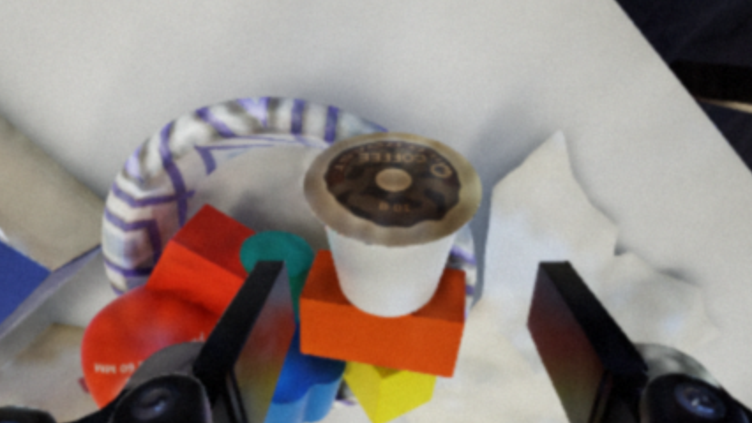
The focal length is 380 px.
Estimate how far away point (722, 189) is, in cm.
18.1
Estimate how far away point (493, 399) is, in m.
0.211
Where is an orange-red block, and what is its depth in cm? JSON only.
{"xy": [332, 316], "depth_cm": 13.7}
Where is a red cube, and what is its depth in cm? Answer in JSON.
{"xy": [207, 254], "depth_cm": 14.0}
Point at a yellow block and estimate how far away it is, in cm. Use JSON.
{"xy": [401, 390], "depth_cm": 15.2}
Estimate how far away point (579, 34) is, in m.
0.150
